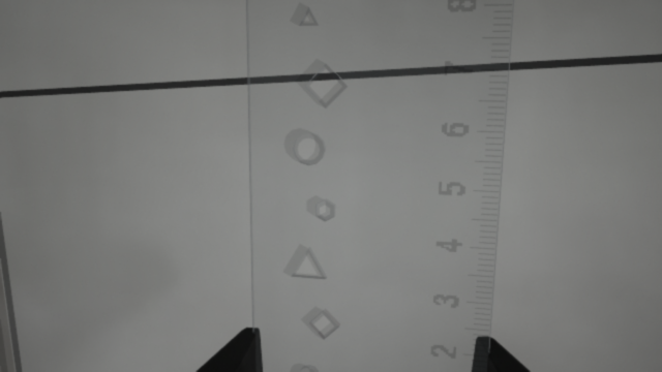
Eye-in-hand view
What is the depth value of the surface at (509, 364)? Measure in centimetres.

roughly 9.6 centimetres

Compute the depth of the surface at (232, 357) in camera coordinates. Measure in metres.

roughly 0.097 metres

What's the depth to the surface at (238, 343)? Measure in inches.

roughly 4.1 inches

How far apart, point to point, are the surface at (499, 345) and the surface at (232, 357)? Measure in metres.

roughly 0.049 metres

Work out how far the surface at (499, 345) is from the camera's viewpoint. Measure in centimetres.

roughly 10.5 centimetres

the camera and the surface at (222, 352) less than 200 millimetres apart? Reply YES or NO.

YES

